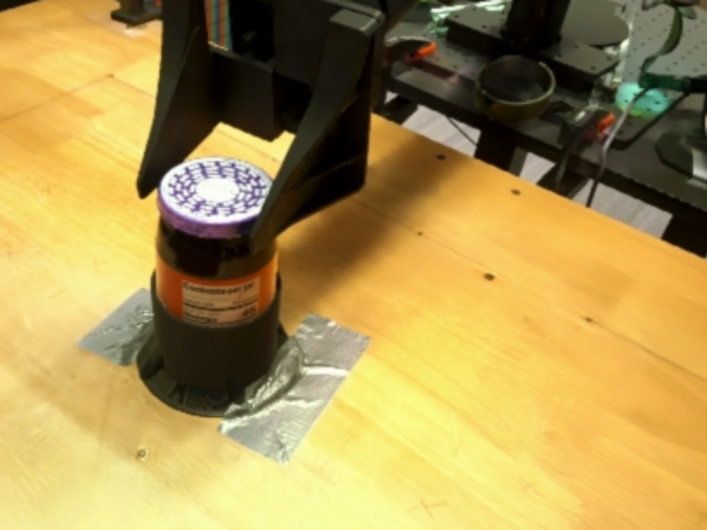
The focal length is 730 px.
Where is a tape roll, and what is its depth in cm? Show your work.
Position in the image: (487, 70)
Opposite edges: (473, 96), (554, 80)
Apparent size = sqrt((554 - 473)^2 + (96 - 80)^2) = 83 px
Actual size ≈ 8.7 cm
Depth = focal length * actual size / apparent size = 730 * 8.7 / 83 = 76.5 cm
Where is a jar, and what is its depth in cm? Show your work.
Position in the image: (208, 265)
Opposite edges: (156, 265), (275, 288)
Apparent size = sqrt((275 - 156)^2 + (288 - 265)^2) = 121 px
Actual size ≈ 7.0 cm
Depth = focal length * actual size / apparent size = 730 * 7.0 / 121 = 42.2 cm
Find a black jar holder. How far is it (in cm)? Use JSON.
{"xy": [278, 385], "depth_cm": 46.6}
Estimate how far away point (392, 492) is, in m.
0.420
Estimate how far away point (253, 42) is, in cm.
40.5
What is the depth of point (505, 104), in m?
0.776
